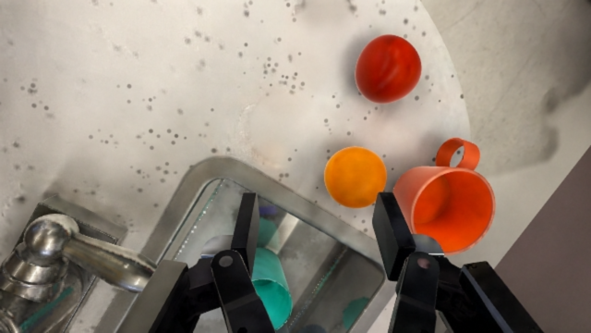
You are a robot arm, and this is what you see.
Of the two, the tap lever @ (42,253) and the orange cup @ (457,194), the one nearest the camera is the tap lever.
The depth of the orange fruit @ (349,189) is 19 cm.
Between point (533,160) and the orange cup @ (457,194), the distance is 86 cm.
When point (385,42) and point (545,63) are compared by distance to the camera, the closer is point (385,42).
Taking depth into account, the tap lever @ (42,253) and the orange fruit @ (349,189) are 17 cm apart.
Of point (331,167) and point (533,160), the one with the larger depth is point (533,160).
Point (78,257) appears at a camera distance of 17 cm.
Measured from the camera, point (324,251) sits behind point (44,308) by 15 cm.
